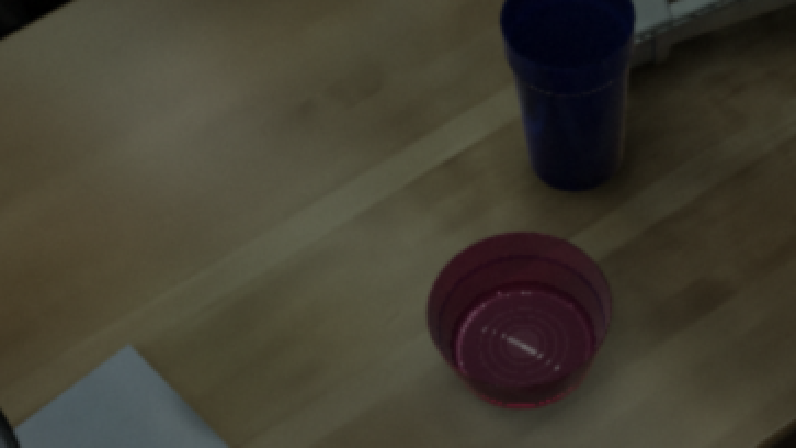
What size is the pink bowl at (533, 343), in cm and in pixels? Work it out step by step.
Actual span ~ 11.7 cm
Opposite edges: (428, 320), (609, 320)
Span in the image = 609 - 428 = 181 px
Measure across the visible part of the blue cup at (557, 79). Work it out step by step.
Actual span ~ 7.4 cm
Opposite edges: (513, 79), (626, 79)
Span in the image = 626 - 513 = 113 px
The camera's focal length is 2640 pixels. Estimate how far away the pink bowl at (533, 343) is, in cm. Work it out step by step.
Depth = focal length * actual span / span in the image = 2640 * 11.7 / 181 = 170.7 cm
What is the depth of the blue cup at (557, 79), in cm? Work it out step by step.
Depth = focal length * actual span / span in the image = 2640 * 7.4 / 113 = 172.9 cm
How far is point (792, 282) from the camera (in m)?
1.765
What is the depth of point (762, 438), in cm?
169.0
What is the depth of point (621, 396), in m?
1.711
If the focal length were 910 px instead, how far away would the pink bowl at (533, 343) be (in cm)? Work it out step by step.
Depth = focal length * actual span / span in the image = 910 * 11.7 / 181 = 58.8 cm
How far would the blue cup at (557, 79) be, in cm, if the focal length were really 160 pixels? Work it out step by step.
Depth = focal length * actual span / span in the image = 160 * 7.4 / 113 = 10.5 cm
